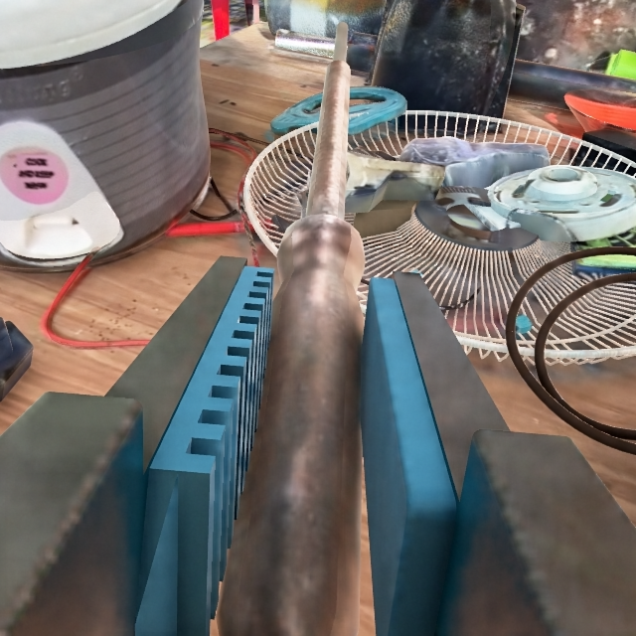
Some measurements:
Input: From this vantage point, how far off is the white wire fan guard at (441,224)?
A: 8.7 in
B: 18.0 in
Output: B
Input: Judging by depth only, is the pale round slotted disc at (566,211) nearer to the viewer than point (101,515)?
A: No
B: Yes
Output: A
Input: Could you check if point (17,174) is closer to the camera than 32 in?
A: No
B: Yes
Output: B
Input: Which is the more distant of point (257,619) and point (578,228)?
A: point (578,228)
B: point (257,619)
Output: A
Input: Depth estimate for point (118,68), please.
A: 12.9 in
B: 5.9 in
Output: A
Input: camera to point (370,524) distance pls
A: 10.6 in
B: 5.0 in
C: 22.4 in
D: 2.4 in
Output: D
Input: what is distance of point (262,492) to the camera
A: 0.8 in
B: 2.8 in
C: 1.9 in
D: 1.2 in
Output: B
